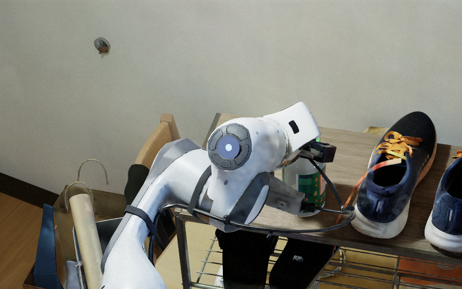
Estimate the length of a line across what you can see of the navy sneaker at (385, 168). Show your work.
True size ≈ 9.7 cm
Edges: (369, 160), (416, 185)
Apparent size = sqrt((416 - 369)^2 + (185 - 160)^2) = 53 px
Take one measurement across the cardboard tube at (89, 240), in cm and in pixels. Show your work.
True size ≈ 4.5 cm
Edges: (78, 243), (99, 239)
Apparent size = sqrt((99 - 78)^2 + (243 - 239)^2) = 21 px
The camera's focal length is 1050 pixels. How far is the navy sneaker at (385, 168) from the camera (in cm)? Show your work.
Depth = focal length * true size / apparent size = 1050 * 9.7 / 53 = 192.2 cm
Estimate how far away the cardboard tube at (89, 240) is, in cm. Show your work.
Depth = focal length * true size / apparent size = 1050 * 4.5 / 21 = 225.0 cm
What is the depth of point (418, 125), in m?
1.988
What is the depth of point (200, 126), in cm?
317.8
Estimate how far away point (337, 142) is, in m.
2.070
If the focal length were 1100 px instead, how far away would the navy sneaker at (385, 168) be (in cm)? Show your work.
Depth = focal length * true size / apparent size = 1100 * 9.7 / 53 = 201.3 cm
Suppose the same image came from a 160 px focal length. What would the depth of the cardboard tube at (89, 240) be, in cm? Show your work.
Depth = focal length * true size / apparent size = 160 * 4.5 / 21 = 34.3 cm
